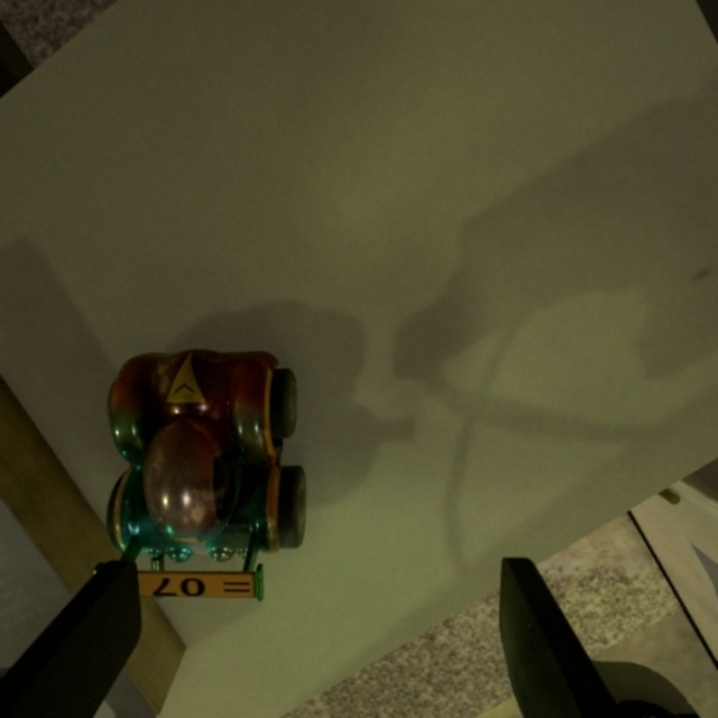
What's the depth of the toy car at column 182, row 452 in this frame?
[A] 32 centimeters
[B] 20 centimeters
[C] 13 centimeters
[D] 51 centimeters
=> C
Measure pixel column 5, row 88 to the toy car at column 182, row 452, straight line.
[A] 32 centimeters
[B] 5 centimeters
[C] 18 centimeters
[D] 10 centimeters
=> A
Which one is farther, camera-wise: pixel column 411, row 625 or pixel column 30, row 647?
[A] pixel column 30, row 647
[B] pixel column 411, row 625
=> B
